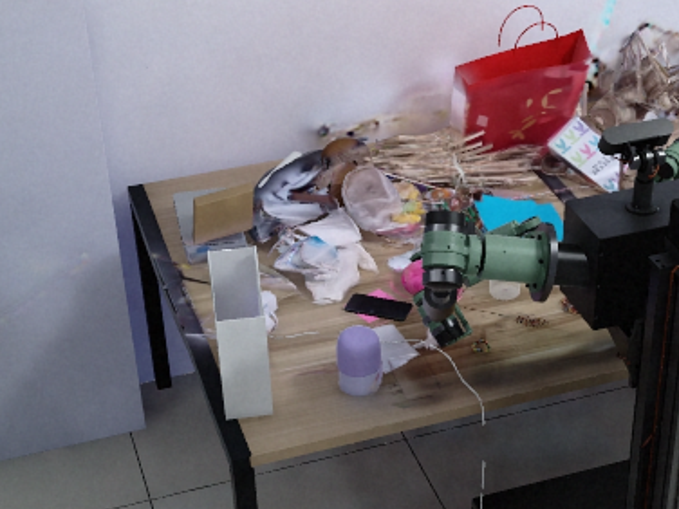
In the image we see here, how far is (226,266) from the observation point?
3290mm

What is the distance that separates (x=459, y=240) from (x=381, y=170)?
1164mm

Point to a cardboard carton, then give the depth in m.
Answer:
(210, 210), 3.640 m

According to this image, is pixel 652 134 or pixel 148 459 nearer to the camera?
pixel 652 134

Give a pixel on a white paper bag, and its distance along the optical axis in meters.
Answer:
(244, 342), 3.050 meters

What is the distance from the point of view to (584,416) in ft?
14.01

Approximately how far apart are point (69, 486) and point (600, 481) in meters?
1.60

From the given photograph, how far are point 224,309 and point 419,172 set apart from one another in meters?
0.87

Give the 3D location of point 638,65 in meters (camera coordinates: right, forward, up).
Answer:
(0.929, 4.228, 0.586)

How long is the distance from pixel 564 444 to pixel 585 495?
0.73 metres

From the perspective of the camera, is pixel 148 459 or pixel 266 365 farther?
pixel 148 459

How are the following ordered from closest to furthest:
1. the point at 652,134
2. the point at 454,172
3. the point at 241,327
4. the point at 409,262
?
the point at 652,134 < the point at 241,327 < the point at 409,262 < the point at 454,172

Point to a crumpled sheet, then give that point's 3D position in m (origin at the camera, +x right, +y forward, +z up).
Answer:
(279,206), at (-0.167, 3.763, 0.132)

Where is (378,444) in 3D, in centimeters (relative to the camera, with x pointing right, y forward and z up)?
(12.0, 419.1, -58.7)

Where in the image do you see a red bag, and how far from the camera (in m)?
[524,85], 3.922 m

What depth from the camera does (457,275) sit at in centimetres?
275.3

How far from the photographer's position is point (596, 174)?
13.044 feet

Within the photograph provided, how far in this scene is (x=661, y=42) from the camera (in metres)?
4.30

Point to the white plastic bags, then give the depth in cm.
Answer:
(324,257), 357.3 cm

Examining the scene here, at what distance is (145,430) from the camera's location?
429.6 cm

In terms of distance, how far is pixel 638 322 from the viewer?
9.036 ft

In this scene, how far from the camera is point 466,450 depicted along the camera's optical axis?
4.15 meters
